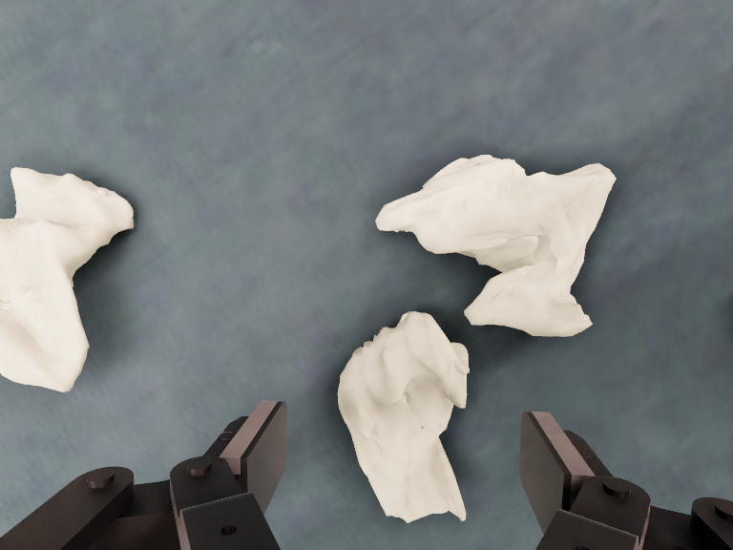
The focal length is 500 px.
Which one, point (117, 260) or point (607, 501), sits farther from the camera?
point (117, 260)

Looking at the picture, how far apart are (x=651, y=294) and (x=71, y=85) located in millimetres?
227

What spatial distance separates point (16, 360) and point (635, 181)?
22.0 centimetres

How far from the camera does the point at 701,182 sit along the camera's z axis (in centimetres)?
17.5

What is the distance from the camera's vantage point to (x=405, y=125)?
0.179 meters

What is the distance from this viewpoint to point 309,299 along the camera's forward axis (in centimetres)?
19.0

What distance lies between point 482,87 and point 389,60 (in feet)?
0.112

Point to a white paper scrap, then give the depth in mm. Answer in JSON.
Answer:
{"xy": [408, 371], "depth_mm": 170}

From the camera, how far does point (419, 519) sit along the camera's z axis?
0.199 meters

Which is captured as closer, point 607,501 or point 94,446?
point 607,501

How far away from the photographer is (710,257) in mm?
178

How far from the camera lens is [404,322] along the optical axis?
17.9 centimetres

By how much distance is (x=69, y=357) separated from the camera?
0.172m

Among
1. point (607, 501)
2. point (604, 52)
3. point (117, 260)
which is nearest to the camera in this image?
point (607, 501)

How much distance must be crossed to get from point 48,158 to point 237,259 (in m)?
0.081

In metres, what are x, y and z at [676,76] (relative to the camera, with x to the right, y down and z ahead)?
(0.107, -0.068, 0.171)

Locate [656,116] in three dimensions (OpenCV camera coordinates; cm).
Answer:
(10.1, -5.5, 17.3)

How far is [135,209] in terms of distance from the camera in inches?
7.46
